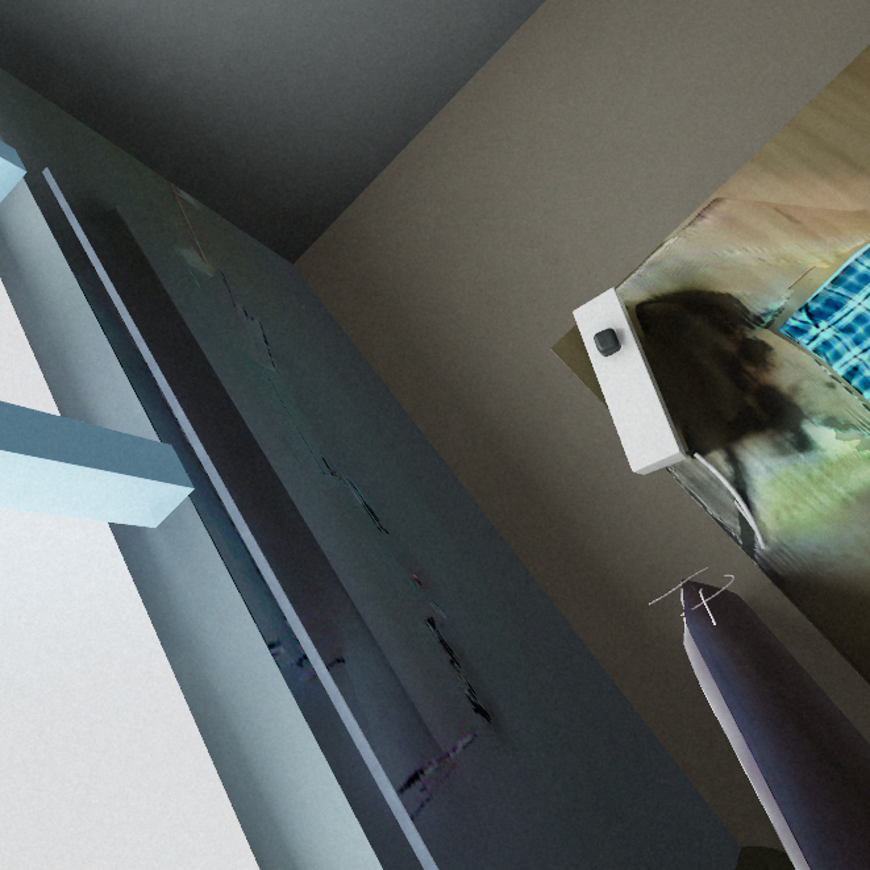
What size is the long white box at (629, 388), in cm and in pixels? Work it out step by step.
Actual span ≈ 20.0 cm
Opposite edges: (593, 299), (661, 468)
Apparent span = √((661 - 593)² + (468 - 299)²) = 182 px
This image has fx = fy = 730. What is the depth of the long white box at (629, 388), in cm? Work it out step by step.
Distance = focal length × actual span / apparent span = 730 × 20.0 / 182 = 80.2 cm
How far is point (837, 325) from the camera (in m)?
0.726
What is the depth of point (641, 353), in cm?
77.2
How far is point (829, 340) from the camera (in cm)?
72.6
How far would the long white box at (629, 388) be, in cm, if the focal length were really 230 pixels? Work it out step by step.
Distance = focal length × actual span / apparent span = 230 × 20.0 / 182 = 25.3 cm
